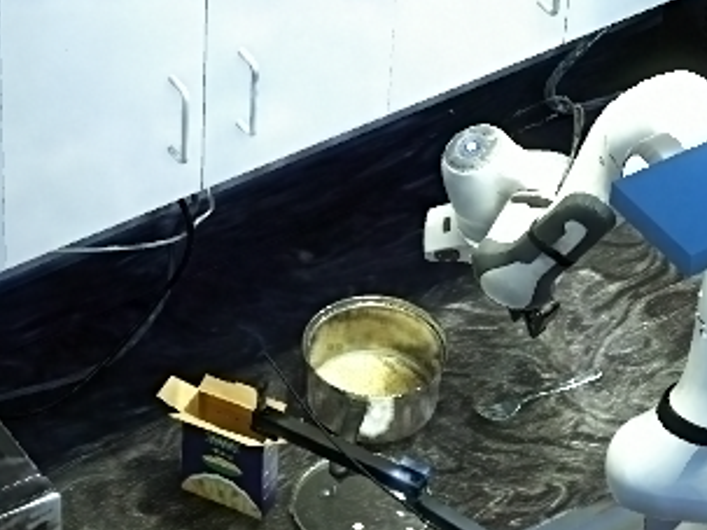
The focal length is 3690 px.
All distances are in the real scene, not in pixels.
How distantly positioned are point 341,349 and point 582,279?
1.154ft

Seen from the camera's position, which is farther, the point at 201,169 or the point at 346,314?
the point at 346,314

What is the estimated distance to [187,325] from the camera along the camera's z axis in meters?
4.577

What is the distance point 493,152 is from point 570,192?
7.38 inches

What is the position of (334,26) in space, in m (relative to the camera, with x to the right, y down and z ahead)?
(-0.020, -0.261, 4.040)

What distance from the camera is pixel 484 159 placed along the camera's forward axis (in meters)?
4.124

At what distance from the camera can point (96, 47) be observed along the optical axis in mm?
3841

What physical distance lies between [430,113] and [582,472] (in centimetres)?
57.7

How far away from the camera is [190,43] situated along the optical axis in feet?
12.860

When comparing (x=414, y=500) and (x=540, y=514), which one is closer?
(x=414, y=500)

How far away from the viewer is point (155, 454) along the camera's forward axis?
14.467ft

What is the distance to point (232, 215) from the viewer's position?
15.168 feet

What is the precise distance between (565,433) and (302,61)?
67.7cm

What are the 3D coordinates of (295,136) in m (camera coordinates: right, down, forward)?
(-0.065, -0.143, 4.111)

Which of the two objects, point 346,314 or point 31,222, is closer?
point 31,222

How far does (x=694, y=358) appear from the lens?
3.810 meters

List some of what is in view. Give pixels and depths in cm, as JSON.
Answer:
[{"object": "cupboard door", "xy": [127, 127], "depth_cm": 394.1}, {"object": "blue pasta box", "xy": [208, 435], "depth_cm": 428.5}, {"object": "silver pot", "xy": [360, 316], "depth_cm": 449.3}]

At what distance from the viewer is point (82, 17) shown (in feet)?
12.473
